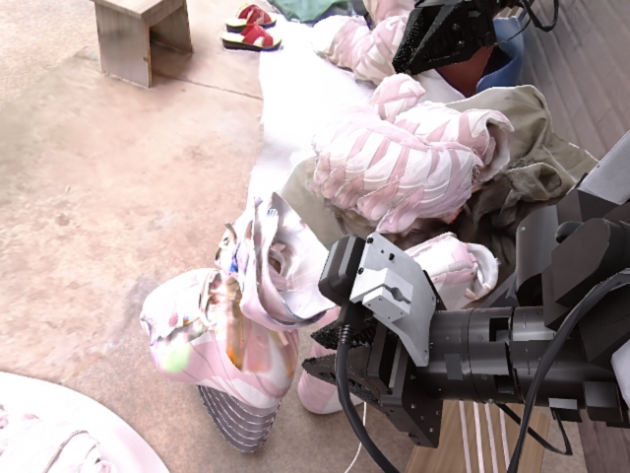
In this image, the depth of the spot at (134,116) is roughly 127.1 centimetres.
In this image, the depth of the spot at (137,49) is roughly 128.6 centimetres.
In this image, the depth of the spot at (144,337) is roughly 85.7 centimetres.
